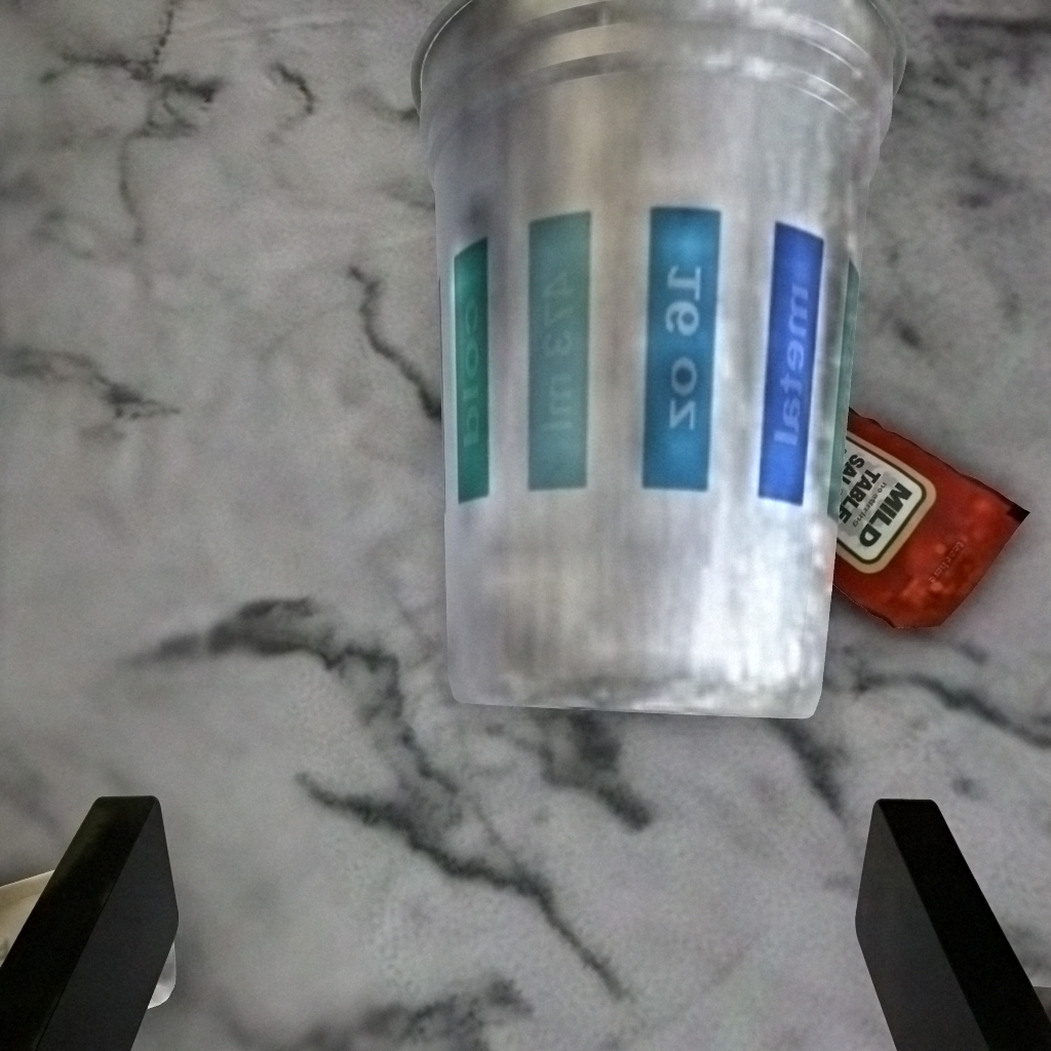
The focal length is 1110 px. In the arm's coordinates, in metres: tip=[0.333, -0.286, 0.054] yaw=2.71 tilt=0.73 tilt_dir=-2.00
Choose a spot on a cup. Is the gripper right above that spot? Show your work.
Cup: at (692, 312)
Going straight down, the gripper lands at: (519, 814)
Error right in the image ≈ 0.028 m
Error up in the image ≈ 0.075 m
Image right, in the arm's axes = (cos(yaw), sin(yaw)) = (cos(2.71), sin(2.71)) = (-0.908, 0.418)
Image up, in the arm's axes = (-sin(yaw), cos(yaw)) = (-0.418, -0.908)
Move = error right × image right + error up × image up = 0.028 × (-0.908, 0.418) + 0.075 × (-0.418, -0.908) = (-0.057, -0.056) m
New position = tip + move = (0.333, -0.286) + (-0.057, -0.056) = (0.276, -0.342) m
Length of the move = √((-0.057)² + (-0.056)²) = 0.080 m
Lined up (within 0.02 m)? 0.080 ≥ 0.02, so no
